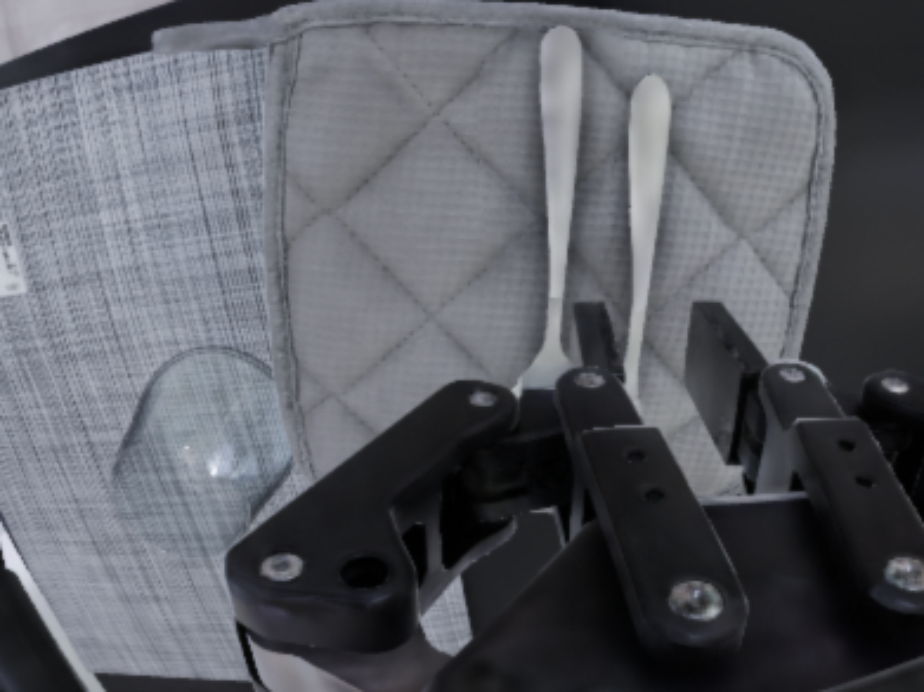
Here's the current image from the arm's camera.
Q: The clear stemless glass sits on which side of the fingers, left or right?
A: left
Q: To point directly at the clear stemless glass, which way does the arm need to shift in the wrist camera view, upward or downward?
A: down
Q: Along the direction of approach, how far does the clear stemless glass lie ahead of the tips?
A: about 12.3 centimetres
Q: Quick one: fingertip distance to pixel [131, 329]?
A: about 33.8 centimetres
Q: Measure how far pixel [145, 187] is from the gripper's fingertips.
A: about 31.1 centimetres
